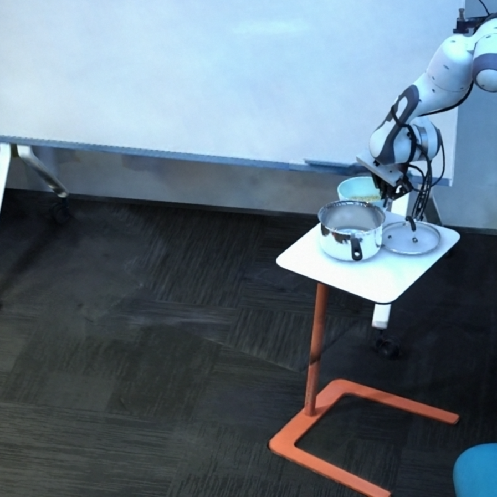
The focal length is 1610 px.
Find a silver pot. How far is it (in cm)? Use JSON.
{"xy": [362, 232], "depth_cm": 415.4}
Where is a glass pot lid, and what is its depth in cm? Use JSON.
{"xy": [421, 240], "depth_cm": 426.4}
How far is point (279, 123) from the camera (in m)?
4.979
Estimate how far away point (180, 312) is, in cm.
517.1
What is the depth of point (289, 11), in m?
4.791
